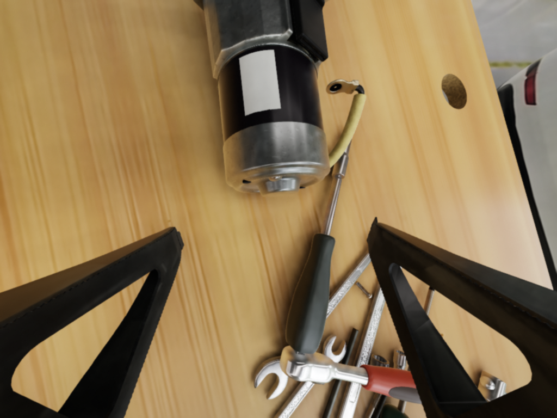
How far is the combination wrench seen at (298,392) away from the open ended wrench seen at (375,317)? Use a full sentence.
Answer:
The straight-line distance between the combination wrench seen at (298,392) and the open ended wrench seen at (375,317) is 91 millimetres.
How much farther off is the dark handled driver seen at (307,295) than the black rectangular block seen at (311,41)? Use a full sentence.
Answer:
From the camera, the dark handled driver seen at (307,295) is more distant than the black rectangular block seen at (311,41) by 38 millimetres.
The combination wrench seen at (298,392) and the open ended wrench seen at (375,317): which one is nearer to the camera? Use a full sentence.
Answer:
Measured from the camera, the closer of the combination wrench seen at (298,392) and the open ended wrench seen at (375,317) is the combination wrench.
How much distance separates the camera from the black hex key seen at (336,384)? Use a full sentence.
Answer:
The camera is separated from the black hex key seen at (336,384) by 162 millimetres.
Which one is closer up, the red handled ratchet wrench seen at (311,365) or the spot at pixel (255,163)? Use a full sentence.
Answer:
Of the two, the red handled ratchet wrench seen at (311,365) and the spot at pixel (255,163), the one nearest the camera is the spot at pixel (255,163).
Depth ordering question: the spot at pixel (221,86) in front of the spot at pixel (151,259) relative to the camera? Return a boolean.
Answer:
false
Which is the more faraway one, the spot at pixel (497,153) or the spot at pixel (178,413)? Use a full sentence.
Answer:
Between the spot at pixel (497,153) and the spot at pixel (178,413), the more distant from the lens is the spot at pixel (497,153).
